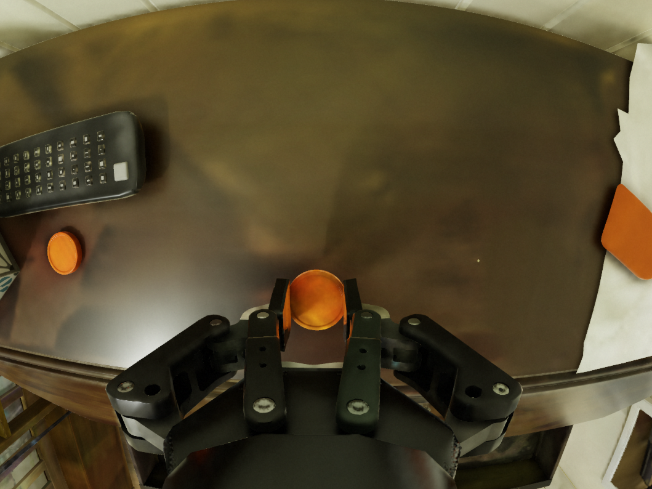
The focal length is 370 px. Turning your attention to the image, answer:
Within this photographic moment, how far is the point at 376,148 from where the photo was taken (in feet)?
0.72

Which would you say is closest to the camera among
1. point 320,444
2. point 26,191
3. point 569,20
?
point 320,444

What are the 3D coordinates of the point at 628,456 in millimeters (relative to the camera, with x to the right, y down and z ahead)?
(946, 640, 722)

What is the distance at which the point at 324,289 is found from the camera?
18.7 cm

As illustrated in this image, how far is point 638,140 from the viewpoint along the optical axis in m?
0.21

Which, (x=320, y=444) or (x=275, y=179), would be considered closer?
(x=320, y=444)

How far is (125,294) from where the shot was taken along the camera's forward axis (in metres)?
0.23

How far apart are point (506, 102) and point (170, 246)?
0.803ft

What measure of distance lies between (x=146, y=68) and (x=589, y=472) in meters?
1.59

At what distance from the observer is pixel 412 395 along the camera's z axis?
24.6 centimetres

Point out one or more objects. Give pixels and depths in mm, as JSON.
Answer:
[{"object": "orange disc", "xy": [321, 297], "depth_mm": 188}, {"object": "black remote control", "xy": [93, 151], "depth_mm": 195}, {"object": "orange spatula", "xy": [626, 214], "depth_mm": 214}]

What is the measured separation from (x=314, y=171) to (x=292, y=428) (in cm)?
16.2

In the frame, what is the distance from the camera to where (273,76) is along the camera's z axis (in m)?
0.21

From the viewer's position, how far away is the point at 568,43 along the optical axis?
208 millimetres

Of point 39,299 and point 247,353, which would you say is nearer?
point 247,353

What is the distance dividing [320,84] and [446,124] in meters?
0.08

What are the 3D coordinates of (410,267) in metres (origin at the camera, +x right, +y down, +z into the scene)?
(0.054, 0.015, 0.229)

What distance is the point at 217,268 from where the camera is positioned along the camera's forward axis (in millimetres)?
229
